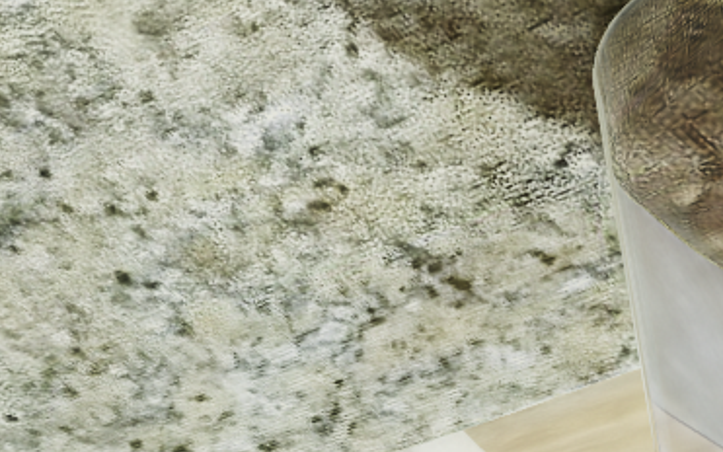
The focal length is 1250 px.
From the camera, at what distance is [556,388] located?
496mm

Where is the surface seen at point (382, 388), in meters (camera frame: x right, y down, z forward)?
(0.009, 0.065, 0.500)

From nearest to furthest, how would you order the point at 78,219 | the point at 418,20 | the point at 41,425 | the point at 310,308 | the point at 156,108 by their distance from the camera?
the point at 418,20 < the point at 156,108 < the point at 78,219 < the point at 310,308 < the point at 41,425

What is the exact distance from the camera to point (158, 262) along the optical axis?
1.473 feet

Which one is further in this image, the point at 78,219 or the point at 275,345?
the point at 275,345

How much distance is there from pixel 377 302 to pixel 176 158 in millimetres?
98

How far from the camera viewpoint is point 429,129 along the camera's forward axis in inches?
15.76

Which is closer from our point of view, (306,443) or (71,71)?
(71,71)

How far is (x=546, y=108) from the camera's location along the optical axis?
0.39 meters

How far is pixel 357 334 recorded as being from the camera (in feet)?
1.56

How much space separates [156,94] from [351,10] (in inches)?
2.76

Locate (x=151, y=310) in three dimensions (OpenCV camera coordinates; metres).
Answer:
(-0.080, 0.032, 0.469)

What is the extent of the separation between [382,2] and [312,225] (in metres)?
0.10

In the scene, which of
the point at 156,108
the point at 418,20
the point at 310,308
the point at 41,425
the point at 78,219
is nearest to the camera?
the point at 418,20

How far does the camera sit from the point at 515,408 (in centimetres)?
50.6

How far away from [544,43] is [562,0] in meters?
0.02

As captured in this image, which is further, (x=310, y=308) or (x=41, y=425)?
(x=41, y=425)

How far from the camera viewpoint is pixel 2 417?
52.2cm

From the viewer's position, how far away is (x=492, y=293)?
1.497ft

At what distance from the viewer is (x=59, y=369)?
0.50 meters

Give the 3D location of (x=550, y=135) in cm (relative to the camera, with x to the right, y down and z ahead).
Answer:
(6.0, -2.9, 40.1)

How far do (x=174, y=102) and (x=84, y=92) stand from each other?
0.094ft

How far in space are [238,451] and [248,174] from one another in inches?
6.48
